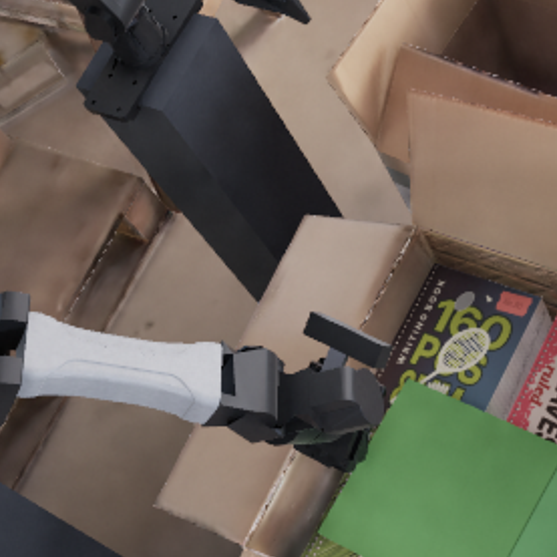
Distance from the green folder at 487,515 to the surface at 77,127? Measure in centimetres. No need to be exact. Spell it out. One hundred sixty-six centimetres
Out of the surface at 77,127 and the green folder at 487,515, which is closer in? The green folder at 487,515
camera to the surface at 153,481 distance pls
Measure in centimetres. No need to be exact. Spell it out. Two hundred thirty-four centimetres
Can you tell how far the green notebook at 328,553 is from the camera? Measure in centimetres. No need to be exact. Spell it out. One hundred forty-four centimetres
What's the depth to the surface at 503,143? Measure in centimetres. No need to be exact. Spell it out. One hundred forty centimetres
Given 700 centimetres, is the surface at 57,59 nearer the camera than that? Yes
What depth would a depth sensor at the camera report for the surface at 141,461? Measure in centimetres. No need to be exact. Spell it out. Two hundred thirty-seven centimetres
